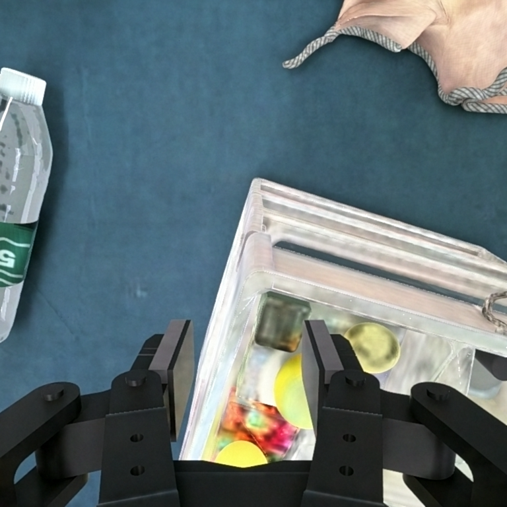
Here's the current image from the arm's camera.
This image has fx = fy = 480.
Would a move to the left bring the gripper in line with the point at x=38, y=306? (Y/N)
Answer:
Y
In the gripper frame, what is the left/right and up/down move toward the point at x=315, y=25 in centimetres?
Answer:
right 5.0 cm and up 14.7 cm
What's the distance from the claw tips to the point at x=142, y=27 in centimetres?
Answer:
31.2 cm
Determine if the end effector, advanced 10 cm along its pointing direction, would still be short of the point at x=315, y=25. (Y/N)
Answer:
Y
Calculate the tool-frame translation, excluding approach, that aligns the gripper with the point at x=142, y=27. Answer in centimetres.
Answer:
left 8.5 cm and up 14.6 cm
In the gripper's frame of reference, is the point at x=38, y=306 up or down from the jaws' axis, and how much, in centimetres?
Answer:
down 8.6 cm
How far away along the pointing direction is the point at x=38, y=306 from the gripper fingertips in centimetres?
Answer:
26.1 cm
